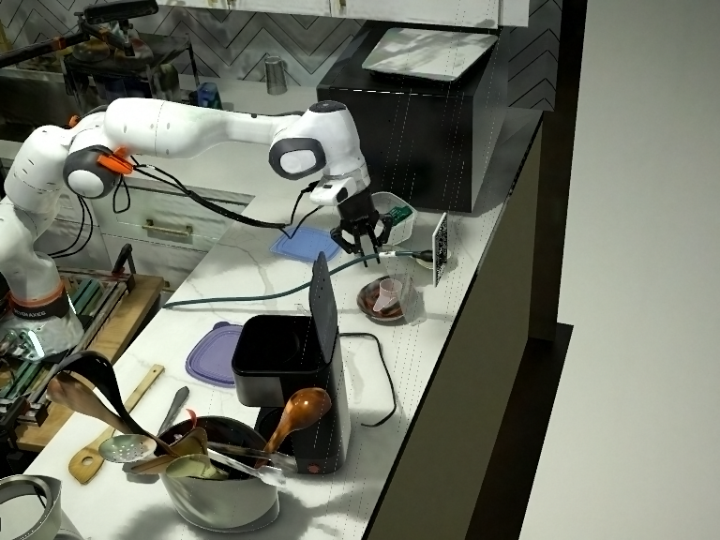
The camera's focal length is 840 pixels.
The wooden utensil at (73,468) has a depth from the camera of 1.52 meters.
The wooden spoon at (83,396) lies at roughly 1.27 meters from the camera.
The surface at (173,97) lies at roughly 2.43 meters from the camera.
